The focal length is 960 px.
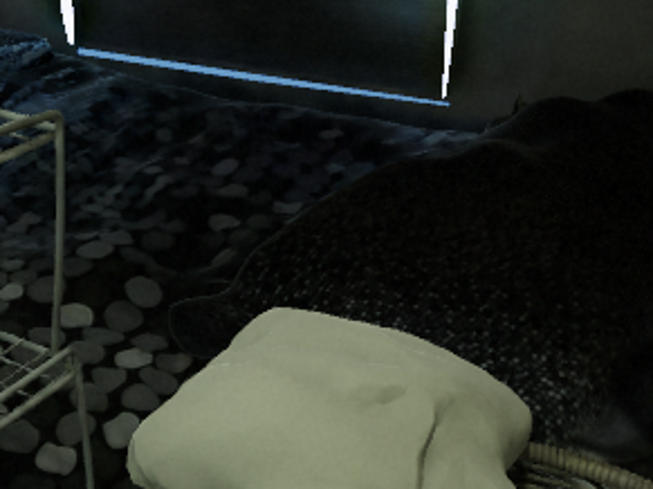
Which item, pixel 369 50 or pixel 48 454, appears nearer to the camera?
pixel 48 454

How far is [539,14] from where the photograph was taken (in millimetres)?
1593

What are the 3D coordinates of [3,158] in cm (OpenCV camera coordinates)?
(-19.8, -5.4, 57.7)

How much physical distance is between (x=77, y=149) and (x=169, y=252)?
365mm

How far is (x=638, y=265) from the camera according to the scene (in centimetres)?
92.3

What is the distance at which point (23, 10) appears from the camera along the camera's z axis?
1945mm

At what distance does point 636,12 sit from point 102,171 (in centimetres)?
82.8

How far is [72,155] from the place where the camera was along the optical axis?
139.9cm

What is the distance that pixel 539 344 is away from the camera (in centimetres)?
81.7

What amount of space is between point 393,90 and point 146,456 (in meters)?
1.44

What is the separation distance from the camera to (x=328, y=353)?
387 mm

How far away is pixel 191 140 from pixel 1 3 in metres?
0.71

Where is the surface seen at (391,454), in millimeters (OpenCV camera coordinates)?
(23, 74, 342)

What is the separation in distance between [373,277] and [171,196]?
1.577 ft

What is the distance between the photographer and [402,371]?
0.38 metres

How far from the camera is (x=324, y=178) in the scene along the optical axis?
4.596ft

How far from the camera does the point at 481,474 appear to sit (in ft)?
1.20

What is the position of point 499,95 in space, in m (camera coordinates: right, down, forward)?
(0.279, -0.242, 1.669)

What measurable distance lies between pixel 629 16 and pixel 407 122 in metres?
0.39
